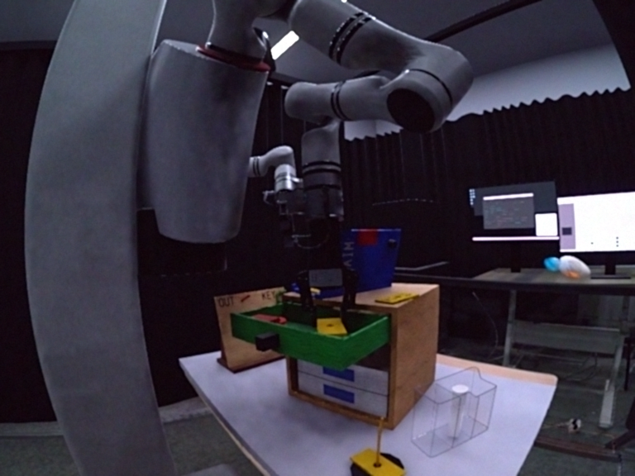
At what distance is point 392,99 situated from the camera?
278mm

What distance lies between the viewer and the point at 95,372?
0.281 meters

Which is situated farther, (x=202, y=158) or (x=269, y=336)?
(x=269, y=336)

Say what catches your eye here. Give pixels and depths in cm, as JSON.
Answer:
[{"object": "spike", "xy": [392, 458], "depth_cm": 33.4}, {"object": "taxi ticket", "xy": [402, 296], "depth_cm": 47.3}]

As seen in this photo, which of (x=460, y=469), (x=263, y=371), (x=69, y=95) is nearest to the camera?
(x=69, y=95)

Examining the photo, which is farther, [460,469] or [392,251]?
[392,251]

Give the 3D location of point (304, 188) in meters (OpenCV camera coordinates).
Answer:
(-0.018, -0.071, 0.428)

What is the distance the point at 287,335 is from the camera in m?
0.379

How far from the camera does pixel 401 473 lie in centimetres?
29.3

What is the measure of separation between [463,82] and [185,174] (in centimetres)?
33.7

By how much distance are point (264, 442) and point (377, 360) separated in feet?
0.780

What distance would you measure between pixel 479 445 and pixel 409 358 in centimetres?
19.1

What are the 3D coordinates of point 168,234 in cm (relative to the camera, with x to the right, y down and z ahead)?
(-18.9, -0.5, 35.1)

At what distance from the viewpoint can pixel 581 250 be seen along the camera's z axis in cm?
106.1

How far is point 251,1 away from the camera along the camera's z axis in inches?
10.34

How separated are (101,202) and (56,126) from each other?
12.1cm

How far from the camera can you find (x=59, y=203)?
0.874 feet

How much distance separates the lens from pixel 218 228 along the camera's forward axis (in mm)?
372
